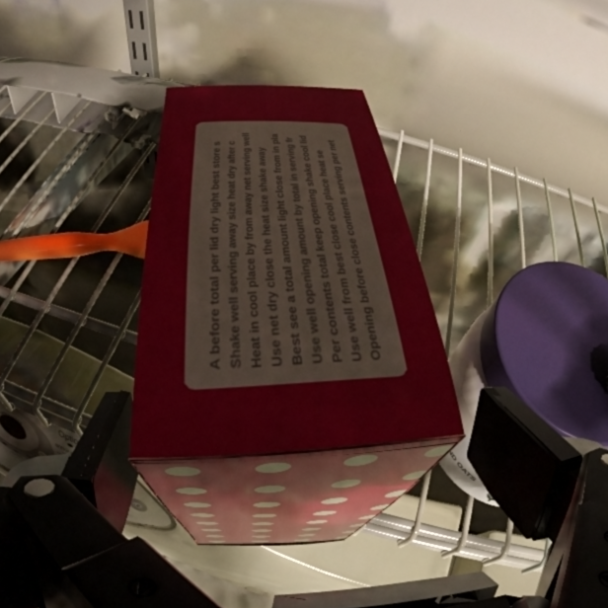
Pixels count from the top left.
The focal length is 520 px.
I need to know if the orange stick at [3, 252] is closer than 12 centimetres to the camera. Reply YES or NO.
NO
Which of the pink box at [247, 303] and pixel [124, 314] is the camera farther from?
Pixel [124, 314] is the farther one.
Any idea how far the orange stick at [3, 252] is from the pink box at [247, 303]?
Around 0.236 metres, point to point.
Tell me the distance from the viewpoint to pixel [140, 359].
About 0.100 metres from the camera.
